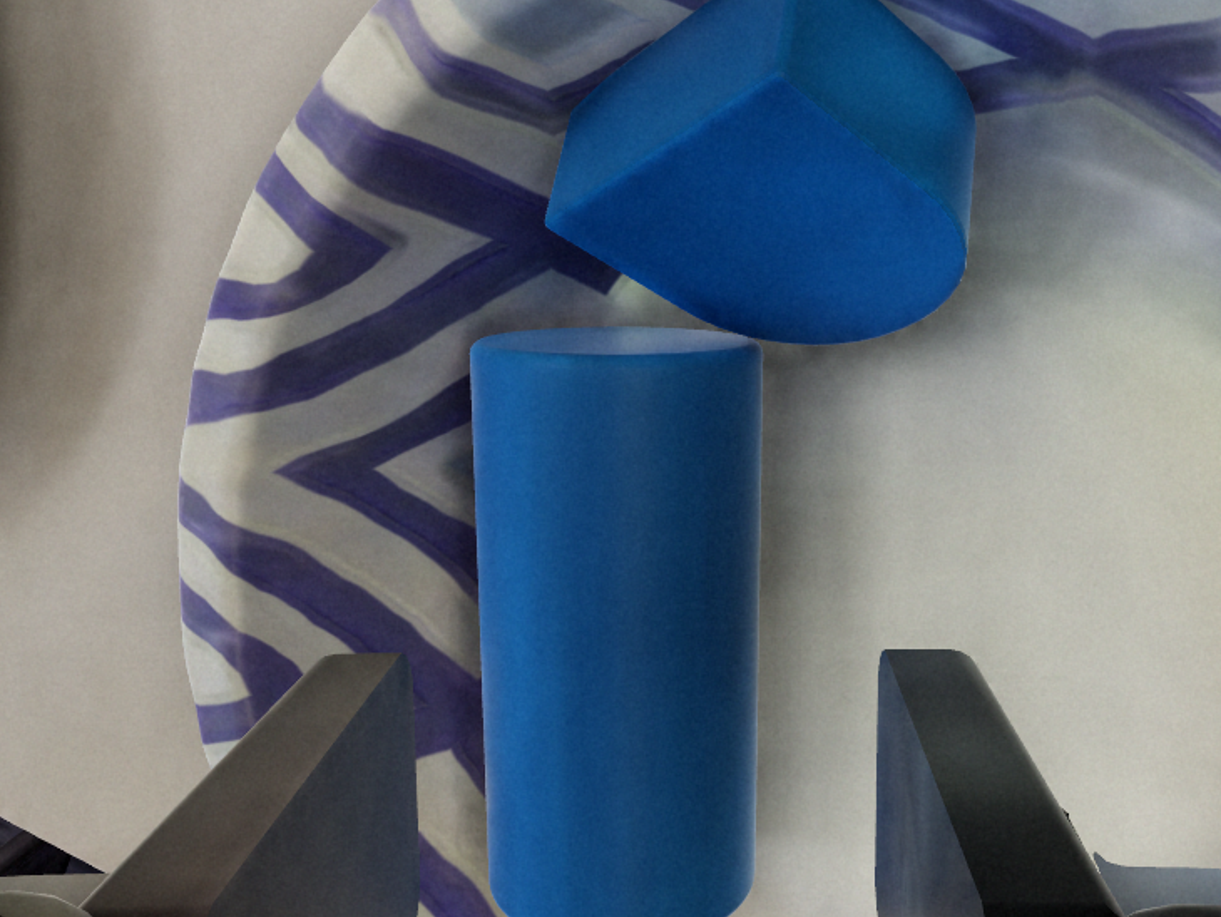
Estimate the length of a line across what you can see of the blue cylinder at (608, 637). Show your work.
Actual span ≈ 2.8 cm
Opposite edges: (480, 637), (758, 637)
Span in pixels = 758 - 480 = 278 px
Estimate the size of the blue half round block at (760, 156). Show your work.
Actual span ≈ 3.5 cm
Opposite edges: (643, 50), (933, 312)
Span in pixels = sqrt((933 - 643)^2 + (312 - 50)^2) = 391 px
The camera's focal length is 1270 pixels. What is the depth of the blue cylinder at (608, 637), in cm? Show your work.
Distance = focal length * actual span / span in pixels = 1270 * 2.8 / 278 = 12.8 cm
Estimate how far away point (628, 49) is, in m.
0.112
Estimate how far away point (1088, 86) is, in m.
0.105
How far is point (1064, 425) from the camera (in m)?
0.125
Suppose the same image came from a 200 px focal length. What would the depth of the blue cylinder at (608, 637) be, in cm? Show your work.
Distance = focal length * actual span / span in pixels = 200 * 2.8 / 278 = 2.0 cm
